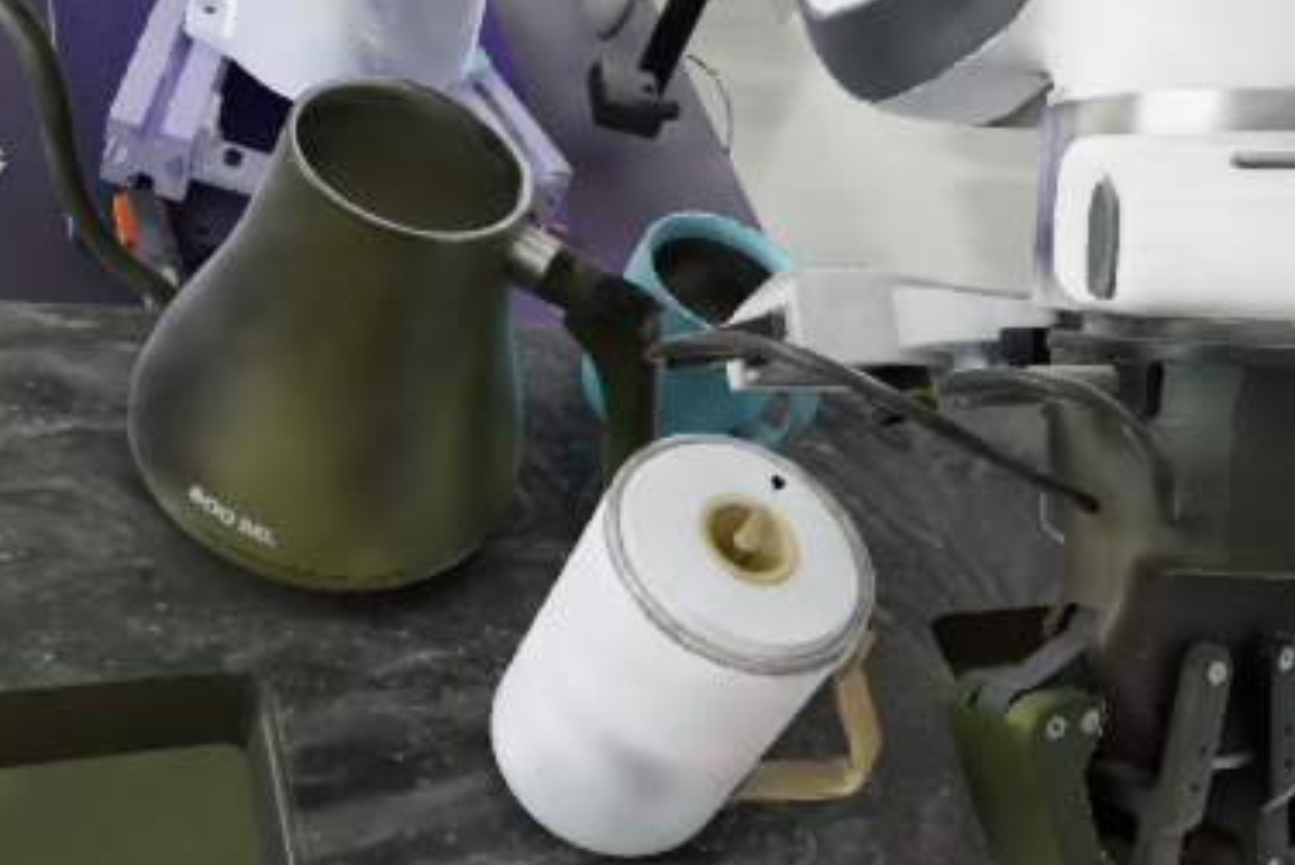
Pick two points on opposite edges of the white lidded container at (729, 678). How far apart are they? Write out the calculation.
True span ≈ 12.1 cm
Endpoints: (557, 582), (874, 760)
Span in pixels = √((874 − 557)² + (760 − 582)²) = 364 px
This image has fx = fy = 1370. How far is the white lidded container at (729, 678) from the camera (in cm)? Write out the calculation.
Depth = focal length × true span / span in pixels = 1370 × 12.1 / 364 = 45.5 cm
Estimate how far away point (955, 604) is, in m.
0.644
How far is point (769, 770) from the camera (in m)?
0.497
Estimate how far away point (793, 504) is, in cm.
44.8
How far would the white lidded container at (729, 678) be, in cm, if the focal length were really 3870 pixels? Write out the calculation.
Depth = focal length × true span / span in pixels = 3870 × 12.1 / 364 = 128.6 cm
